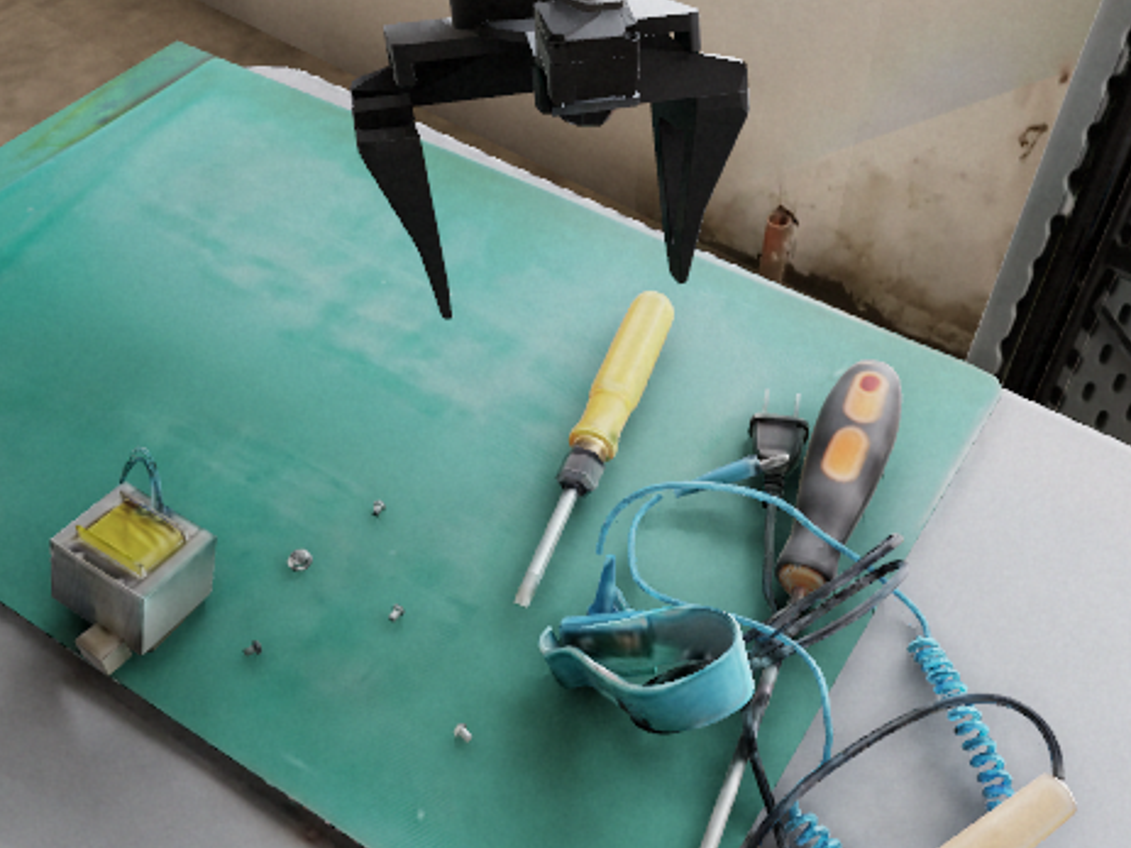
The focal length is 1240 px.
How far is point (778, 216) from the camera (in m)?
1.591
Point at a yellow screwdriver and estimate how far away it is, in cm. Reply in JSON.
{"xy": [577, 475], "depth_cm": 47.1}
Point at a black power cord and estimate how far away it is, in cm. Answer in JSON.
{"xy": [753, 846], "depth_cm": 37.9}
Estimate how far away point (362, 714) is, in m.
0.417
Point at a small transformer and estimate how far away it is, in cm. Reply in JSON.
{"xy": [130, 577], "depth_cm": 41.2}
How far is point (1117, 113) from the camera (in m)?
1.066
